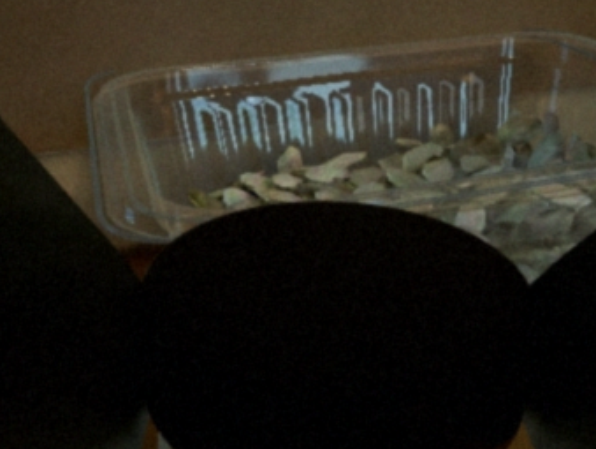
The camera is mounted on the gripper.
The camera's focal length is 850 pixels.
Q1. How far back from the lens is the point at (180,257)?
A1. 0.100 metres

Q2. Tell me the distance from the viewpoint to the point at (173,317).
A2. 0.088 metres

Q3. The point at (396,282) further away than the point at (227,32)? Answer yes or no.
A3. no

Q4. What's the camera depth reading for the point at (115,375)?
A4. 0.082 metres

